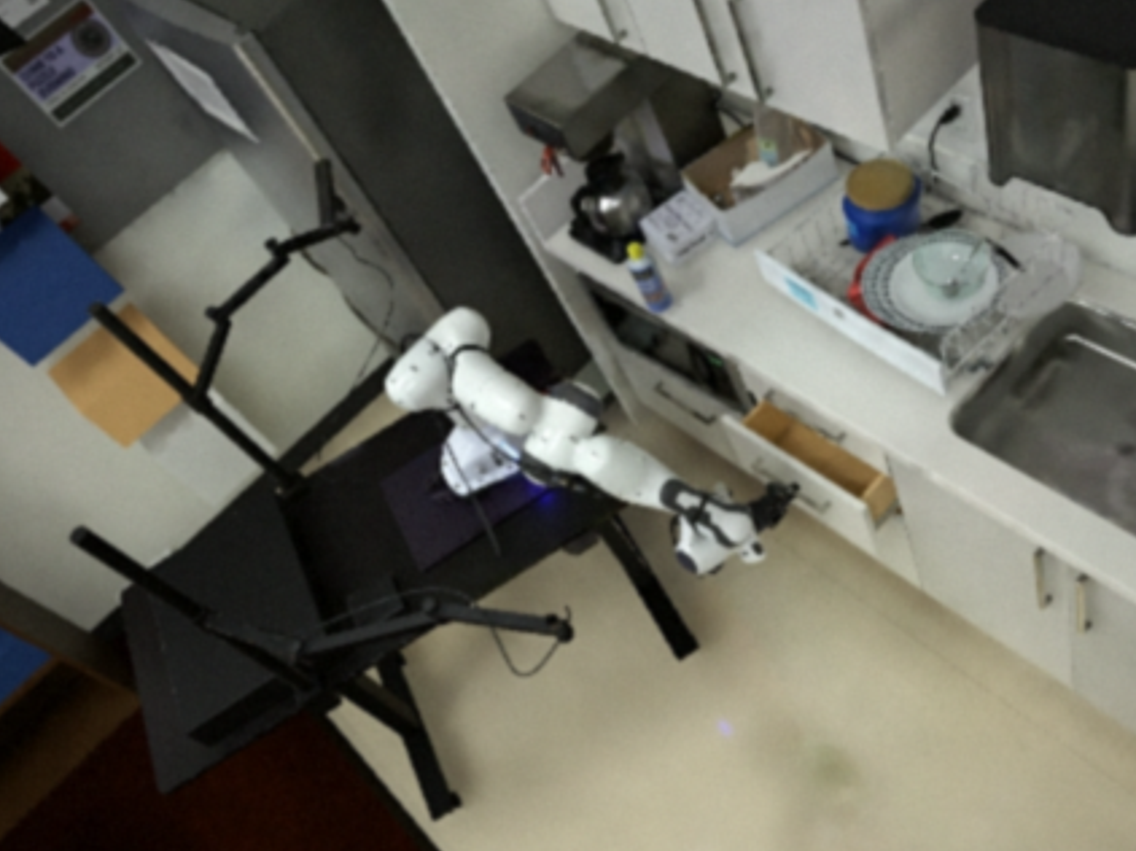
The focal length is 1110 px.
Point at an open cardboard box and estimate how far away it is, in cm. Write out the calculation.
Pixel: (806, 176)
Endpoints: (734, 132), (788, 211)
Apparent size = √((788 − 734)² + (211 − 132)²) = 96 px
Physical size ≈ 25.0 cm
Distance from the camera = focal length × physical size / apparent size = 1110 × 25.0 / 96 = 289.1 cm
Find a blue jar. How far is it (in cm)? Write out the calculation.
Pixel: (900, 216)
Endpoints: (845, 227), (920, 203)
Apparent size = √((920 − 845)² + (227 − 203)²) = 79 px
Physical size ≈ 17.5 cm
Distance from the camera = focal length × physical size / apparent size = 1110 × 17.5 / 79 = 245.9 cm
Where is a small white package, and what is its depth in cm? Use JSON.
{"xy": [679, 241], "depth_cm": 270.9}
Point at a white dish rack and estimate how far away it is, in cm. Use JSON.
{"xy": [916, 364], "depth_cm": 224.9}
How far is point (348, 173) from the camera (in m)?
2.577
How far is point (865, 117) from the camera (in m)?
2.042
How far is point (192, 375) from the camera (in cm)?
318.8
